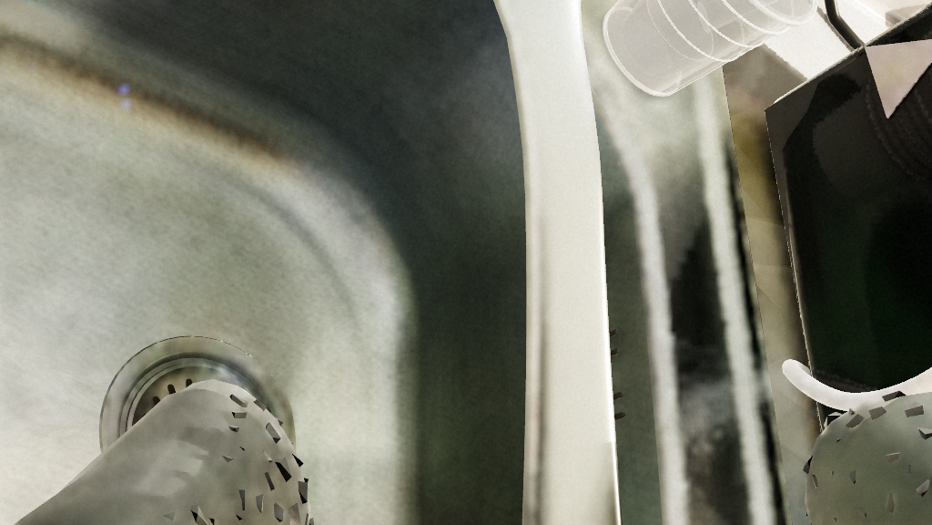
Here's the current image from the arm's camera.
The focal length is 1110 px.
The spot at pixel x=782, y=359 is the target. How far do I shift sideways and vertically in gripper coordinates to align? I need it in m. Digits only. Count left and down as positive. -0.135, 0.187
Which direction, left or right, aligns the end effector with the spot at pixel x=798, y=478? right
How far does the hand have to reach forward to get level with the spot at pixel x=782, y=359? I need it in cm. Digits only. 37.1
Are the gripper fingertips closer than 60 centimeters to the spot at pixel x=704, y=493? Yes
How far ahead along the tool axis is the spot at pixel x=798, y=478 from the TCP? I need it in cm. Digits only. 32.6
